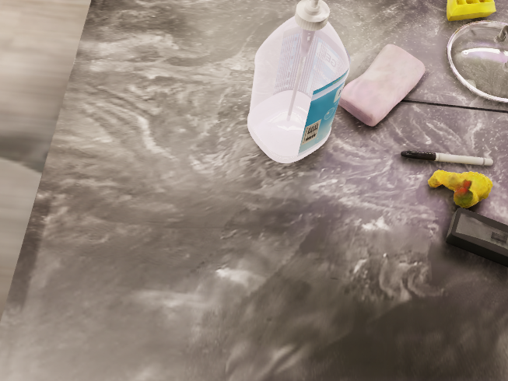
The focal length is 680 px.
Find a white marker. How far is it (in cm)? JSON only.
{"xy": [467, 161], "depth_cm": 100.8}
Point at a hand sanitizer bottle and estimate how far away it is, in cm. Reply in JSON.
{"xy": [306, 76], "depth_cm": 84.3}
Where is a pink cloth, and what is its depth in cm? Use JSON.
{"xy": [403, 68], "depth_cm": 107.3}
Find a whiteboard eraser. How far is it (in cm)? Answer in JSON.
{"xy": [467, 227], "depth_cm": 92.9}
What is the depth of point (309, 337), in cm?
87.4
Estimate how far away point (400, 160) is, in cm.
101.7
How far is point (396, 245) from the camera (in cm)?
94.4
